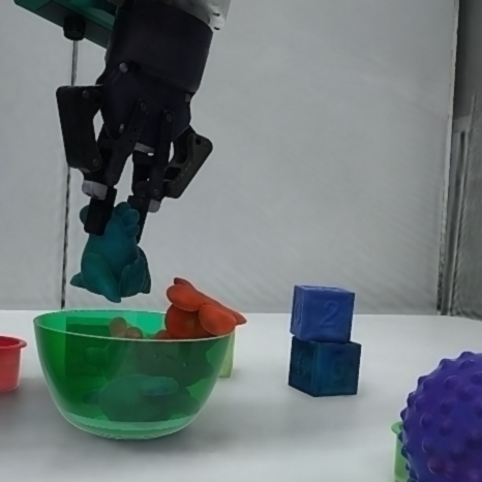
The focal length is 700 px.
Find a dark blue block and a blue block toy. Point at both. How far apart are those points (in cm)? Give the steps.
Dark blue block: at (331, 379), depth ≈ 71.2 cm
Blue block toy: at (322, 306), depth ≈ 71.6 cm
Difference across the image ≈ 7.5 cm
Depth difference = 71.6 − 71.2 = 0.4 cm
Distance = √(difference across the image² + depth difference²) = √(7.5² + 0.4²) = 7.5 cm
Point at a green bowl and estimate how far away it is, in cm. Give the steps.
Location: (77, 378)
Opposite edges: (43, 374), (219, 374)
Size in the image = 219 − 43 = 176 px
Physical size ≈ 12.7 cm
Distance = focal length × physical size / size in the image = 700 × 12.7 / 176 = 50.5 cm
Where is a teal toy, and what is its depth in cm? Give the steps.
Location: (127, 270)
Opposite edges: (105, 297), (139, 213)
Size in the image = √((139 − 105)² + (297 − 213)²) = 91 px
Physical size ≈ 6.8 cm
Distance = focal length × physical size / size in the image = 700 × 6.8 / 91 = 52.3 cm
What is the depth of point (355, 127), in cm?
144.8
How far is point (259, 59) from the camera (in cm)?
131.8
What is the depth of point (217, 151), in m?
1.300
